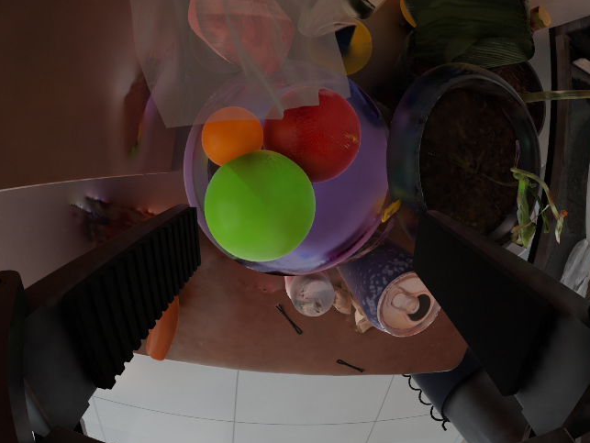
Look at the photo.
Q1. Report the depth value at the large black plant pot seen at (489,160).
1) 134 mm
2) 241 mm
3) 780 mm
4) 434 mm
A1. 2)

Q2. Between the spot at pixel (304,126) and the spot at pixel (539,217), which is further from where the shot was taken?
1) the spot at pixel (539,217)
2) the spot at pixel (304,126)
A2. 1)

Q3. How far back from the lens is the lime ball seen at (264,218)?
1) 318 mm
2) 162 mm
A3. 2)

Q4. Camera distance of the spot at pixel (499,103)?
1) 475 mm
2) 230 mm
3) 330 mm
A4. 2)

